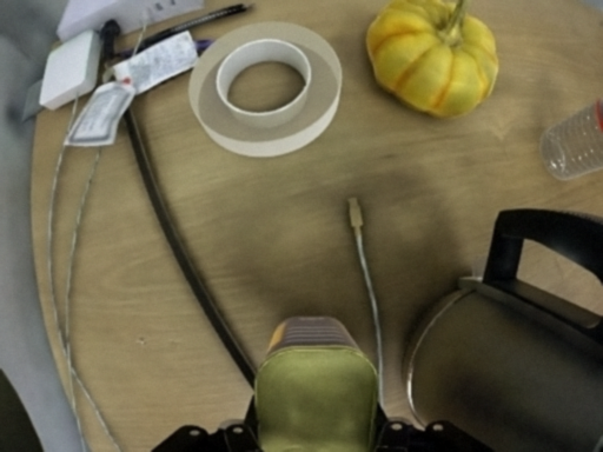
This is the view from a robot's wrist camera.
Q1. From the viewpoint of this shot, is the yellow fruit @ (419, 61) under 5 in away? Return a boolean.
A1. False

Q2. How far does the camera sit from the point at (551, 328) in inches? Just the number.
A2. 4.4

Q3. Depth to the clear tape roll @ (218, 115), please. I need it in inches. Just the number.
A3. 8.5

